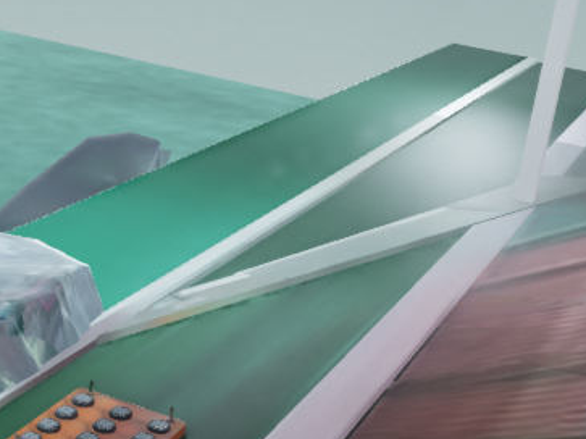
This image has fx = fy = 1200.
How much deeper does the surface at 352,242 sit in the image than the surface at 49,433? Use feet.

2.7

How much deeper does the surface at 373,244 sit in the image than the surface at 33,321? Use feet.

2.3

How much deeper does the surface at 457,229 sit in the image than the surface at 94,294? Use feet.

2.2

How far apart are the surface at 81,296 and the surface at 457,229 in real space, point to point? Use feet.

3.1

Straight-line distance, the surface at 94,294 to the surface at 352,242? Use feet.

2.1

